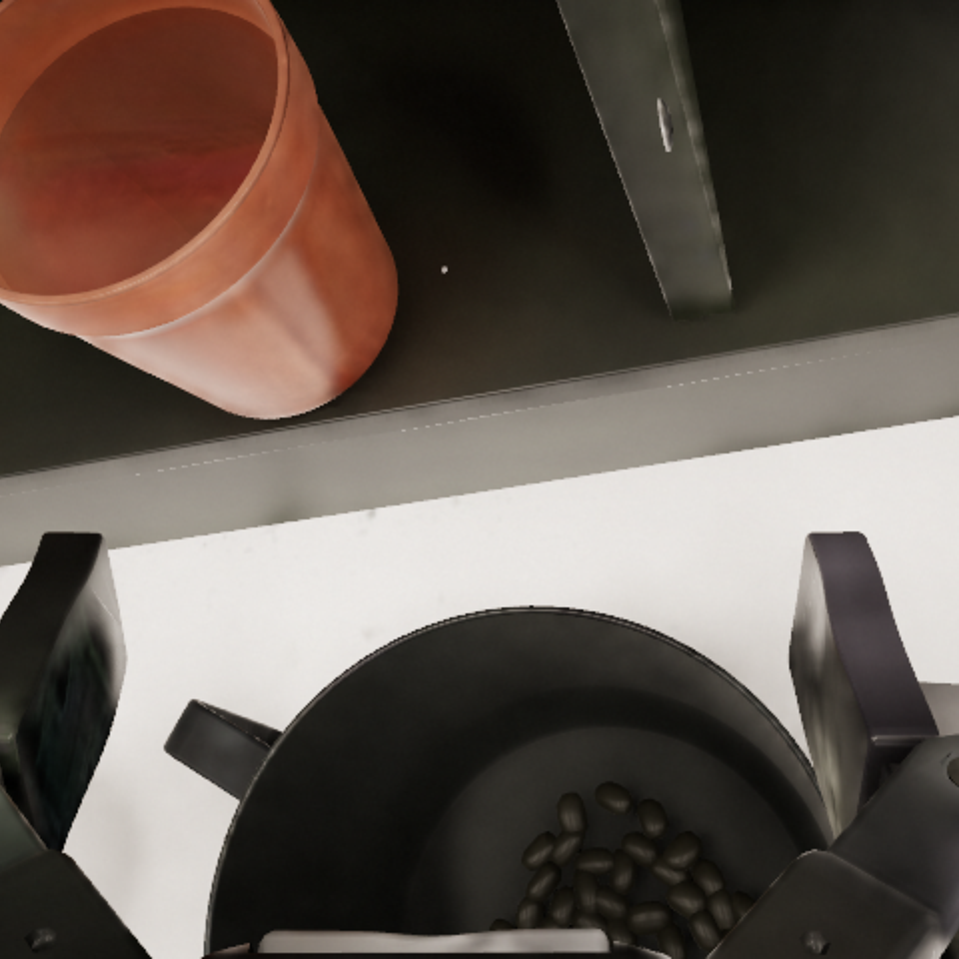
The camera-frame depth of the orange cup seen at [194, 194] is 31.1 centimeters.
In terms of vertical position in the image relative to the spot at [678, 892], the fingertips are further up.
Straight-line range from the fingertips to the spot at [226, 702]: 21.5 centimeters.
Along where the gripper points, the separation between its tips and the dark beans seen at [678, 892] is 6.8 centimeters.
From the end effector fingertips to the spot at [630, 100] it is 7.8 centimeters.
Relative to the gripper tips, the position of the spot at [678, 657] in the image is lower.
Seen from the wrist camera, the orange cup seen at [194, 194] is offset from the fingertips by 6.6 centimeters to the left.
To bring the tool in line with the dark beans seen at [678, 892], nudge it right.
